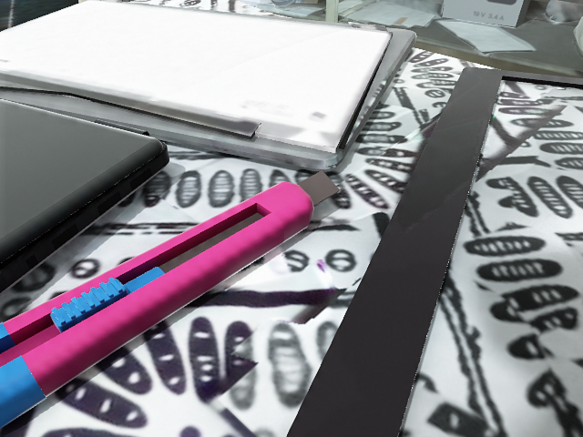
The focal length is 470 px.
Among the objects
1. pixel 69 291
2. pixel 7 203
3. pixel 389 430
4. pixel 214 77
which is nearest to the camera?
pixel 389 430

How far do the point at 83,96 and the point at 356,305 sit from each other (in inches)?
8.60

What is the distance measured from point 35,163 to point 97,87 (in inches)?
4.18

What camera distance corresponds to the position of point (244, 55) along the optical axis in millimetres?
338

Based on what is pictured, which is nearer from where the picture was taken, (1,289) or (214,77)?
(1,289)

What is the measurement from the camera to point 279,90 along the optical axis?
0.948ft

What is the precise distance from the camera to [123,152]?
0.216 metres

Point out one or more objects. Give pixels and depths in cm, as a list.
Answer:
- white rectangular slab (221, 80): 30.3 cm
- black screen bezel (362, 346): 15.3 cm

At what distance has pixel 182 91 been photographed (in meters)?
0.291

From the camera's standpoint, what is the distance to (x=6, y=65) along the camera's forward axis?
0.332 m

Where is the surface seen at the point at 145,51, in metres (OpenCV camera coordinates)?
(-0.108, -0.123, 0.349)

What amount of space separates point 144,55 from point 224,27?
8.2cm

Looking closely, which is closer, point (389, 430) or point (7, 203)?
point (389, 430)

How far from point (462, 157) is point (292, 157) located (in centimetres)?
8.7

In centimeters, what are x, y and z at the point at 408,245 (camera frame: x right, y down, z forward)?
(4.7, 1.1, 19.1)

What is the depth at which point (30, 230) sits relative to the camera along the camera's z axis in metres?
0.173

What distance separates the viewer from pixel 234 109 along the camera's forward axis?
0.269 m

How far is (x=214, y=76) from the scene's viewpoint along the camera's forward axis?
30.9 centimetres
